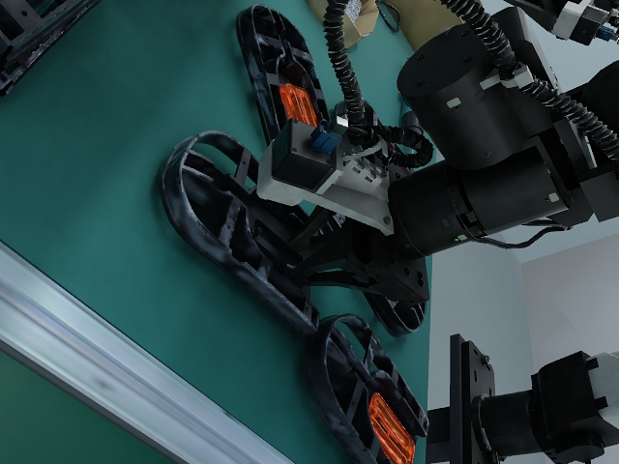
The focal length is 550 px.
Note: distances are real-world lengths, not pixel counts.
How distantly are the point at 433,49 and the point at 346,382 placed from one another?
0.254 m

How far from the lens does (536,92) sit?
0.264 meters

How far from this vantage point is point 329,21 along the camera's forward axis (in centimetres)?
26.0

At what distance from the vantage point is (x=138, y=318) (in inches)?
12.43

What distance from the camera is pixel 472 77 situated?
27.0 centimetres

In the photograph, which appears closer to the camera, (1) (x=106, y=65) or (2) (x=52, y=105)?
(2) (x=52, y=105)

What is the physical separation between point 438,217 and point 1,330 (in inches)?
9.74

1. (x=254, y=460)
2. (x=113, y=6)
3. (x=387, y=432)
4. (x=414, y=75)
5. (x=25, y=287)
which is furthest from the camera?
(x=387, y=432)

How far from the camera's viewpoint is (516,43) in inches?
10.32

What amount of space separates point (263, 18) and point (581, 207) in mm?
342

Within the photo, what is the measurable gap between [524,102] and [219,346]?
23.4 centimetres

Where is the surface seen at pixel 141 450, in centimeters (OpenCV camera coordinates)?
(-9.1, 11.9, 29.7)

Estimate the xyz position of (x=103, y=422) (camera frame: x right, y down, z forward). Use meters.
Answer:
(-0.108, 0.100, 0.285)

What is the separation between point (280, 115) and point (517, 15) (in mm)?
251

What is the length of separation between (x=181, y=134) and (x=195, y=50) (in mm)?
94

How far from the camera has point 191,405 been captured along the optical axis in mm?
326

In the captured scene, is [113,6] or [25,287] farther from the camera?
[113,6]

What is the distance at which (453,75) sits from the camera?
27.5cm

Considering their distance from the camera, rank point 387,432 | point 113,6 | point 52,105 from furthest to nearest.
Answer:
point 387,432 > point 113,6 > point 52,105

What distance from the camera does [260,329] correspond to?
1.303 ft

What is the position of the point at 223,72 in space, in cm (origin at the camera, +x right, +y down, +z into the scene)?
(-7.4, -13.9, 47.4)

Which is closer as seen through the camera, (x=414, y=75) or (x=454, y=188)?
(x=414, y=75)

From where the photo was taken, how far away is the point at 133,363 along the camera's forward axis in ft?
0.999
